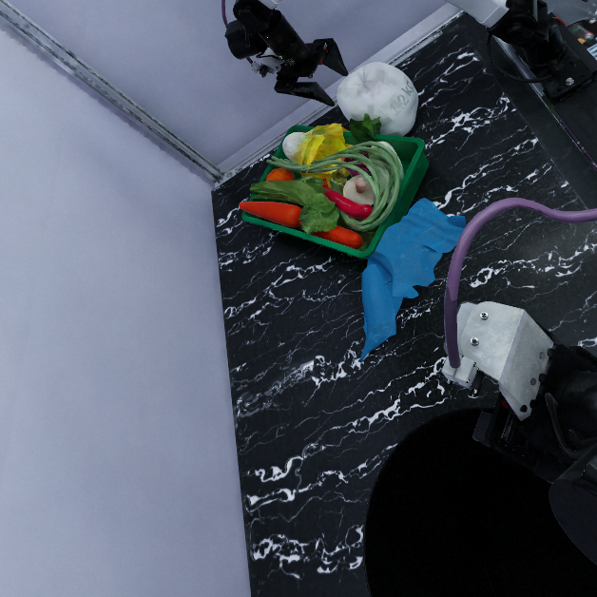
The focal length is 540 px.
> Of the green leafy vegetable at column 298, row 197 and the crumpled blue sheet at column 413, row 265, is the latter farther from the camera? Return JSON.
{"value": false}
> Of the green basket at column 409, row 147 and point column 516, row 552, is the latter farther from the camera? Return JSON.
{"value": false}
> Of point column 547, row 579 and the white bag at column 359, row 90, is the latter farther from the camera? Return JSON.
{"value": true}
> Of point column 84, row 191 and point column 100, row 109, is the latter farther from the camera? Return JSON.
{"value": true}
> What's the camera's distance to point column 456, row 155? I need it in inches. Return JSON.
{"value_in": 38.2}
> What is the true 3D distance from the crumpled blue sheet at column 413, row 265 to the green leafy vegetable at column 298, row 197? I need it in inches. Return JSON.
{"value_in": 11.4}
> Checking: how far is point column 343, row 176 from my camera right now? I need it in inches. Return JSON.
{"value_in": 42.6}
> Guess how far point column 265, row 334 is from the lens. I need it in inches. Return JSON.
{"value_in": 42.6}
